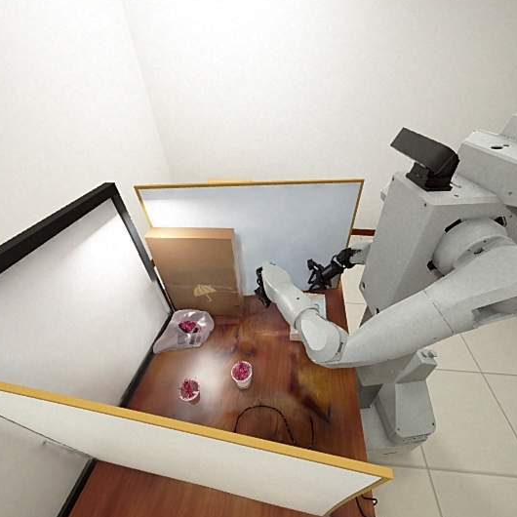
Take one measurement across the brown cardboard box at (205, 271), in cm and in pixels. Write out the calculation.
Physical size ≈ 33.0 cm
Endpoints: (157, 271), (238, 271)
Size in pixels = 238 - 157 = 81 px
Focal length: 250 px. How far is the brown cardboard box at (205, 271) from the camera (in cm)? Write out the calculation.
Depth = focal length · physical size / size in pixels = 250 · 33.0 / 81 = 101.9 cm
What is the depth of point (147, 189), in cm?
85.7
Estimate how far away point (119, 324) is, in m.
0.837
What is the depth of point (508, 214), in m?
0.553
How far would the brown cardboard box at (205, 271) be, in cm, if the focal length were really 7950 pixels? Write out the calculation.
Depth = focal length · physical size / size in pixels = 7950 · 33.0 / 81 = 3238.9 cm
